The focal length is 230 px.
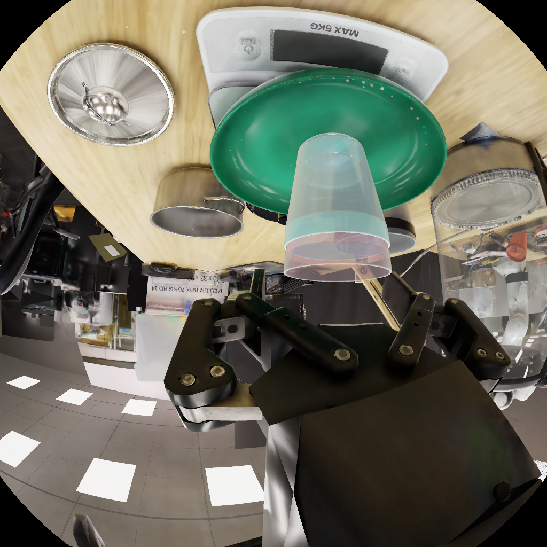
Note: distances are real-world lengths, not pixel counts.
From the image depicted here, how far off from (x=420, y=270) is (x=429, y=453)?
2078 mm

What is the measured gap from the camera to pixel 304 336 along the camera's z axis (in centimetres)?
8.0

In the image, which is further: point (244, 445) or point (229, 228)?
point (244, 445)

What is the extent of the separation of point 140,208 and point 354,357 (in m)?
0.398

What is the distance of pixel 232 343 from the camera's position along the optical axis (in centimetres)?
99.7

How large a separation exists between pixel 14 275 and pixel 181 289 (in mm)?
850

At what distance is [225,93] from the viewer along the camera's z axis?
11.5 cm

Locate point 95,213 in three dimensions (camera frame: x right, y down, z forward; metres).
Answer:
(-0.339, -0.114, 0.348)

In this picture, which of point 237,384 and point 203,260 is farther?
point 203,260

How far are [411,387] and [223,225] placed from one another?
1.063 feet

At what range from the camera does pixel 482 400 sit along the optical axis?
0.027 meters

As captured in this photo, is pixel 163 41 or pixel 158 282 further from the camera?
pixel 158 282

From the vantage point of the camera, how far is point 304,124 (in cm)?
14.1

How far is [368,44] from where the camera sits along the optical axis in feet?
0.250

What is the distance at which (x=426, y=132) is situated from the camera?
0.120 metres

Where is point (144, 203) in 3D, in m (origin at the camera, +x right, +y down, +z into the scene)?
(-0.206, -0.112, 0.325)

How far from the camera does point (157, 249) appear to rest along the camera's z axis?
2.082 feet

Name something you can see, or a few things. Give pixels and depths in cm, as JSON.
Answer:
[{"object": "steel lid", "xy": [112, 76], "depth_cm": 9.4}, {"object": "translucent turquoise cup", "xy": [334, 199], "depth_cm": 12.9}, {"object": "silver metal pot", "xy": [186, 212], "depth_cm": 32.7}, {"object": "green plate", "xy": [244, 154], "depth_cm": 17.9}, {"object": "pink cup", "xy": [367, 263], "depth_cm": 12.0}]
